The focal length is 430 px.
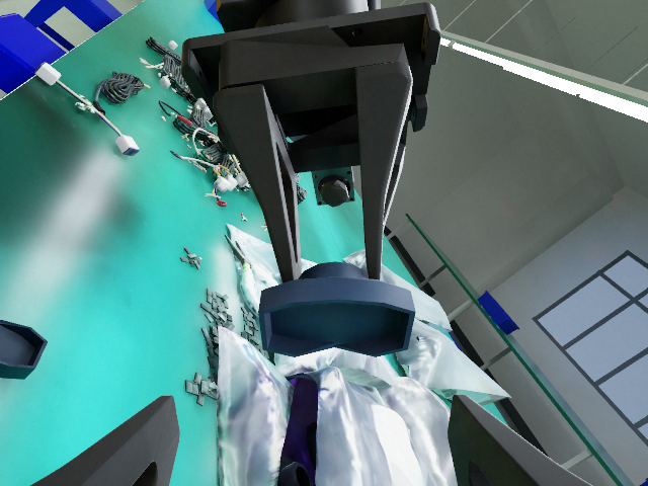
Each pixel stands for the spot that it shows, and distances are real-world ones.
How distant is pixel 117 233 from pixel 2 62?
3.402ft

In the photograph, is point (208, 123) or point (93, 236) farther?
point (208, 123)

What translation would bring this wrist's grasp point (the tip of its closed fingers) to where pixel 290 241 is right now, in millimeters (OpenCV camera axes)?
(-10, -44, 48)

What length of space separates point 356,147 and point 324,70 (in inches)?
2.05

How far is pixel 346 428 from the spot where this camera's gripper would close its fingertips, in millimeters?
243

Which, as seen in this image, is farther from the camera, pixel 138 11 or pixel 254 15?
pixel 138 11

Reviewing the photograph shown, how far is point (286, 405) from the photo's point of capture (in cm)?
34.9

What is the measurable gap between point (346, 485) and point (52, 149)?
390mm

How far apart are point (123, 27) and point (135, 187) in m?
0.624

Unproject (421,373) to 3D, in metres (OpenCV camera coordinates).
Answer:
(0.172, 0.229, 0.751)

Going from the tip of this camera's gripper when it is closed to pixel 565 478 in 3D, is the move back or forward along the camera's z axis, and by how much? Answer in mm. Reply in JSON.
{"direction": "back", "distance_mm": 39}

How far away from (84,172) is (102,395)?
24.5 centimetres

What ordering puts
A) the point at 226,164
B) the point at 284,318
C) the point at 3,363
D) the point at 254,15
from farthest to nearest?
the point at 226,164 → the point at 3,363 → the point at 254,15 → the point at 284,318

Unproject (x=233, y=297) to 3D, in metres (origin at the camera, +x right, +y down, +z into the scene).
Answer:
(-0.102, 0.061, 0.481)

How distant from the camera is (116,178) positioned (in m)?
0.460

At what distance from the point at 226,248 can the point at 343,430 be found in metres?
0.302

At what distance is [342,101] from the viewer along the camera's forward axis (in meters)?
0.169

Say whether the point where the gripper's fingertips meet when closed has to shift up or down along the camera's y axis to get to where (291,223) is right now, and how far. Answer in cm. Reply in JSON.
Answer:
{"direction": "up", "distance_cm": 5.2}

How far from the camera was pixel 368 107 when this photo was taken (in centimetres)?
15.0

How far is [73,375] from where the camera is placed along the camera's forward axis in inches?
10.25

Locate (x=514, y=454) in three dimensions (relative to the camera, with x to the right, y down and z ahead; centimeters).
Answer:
(3.4, 3.8, 7.6)

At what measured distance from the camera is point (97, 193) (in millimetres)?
412

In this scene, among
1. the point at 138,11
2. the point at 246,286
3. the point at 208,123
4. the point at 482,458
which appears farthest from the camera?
the point at 138,11

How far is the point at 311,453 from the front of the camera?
0.389m

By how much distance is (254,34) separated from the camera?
16.5 cm

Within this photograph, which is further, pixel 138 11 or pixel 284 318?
pixel 138 11

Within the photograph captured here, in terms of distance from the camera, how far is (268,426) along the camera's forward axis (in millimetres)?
325
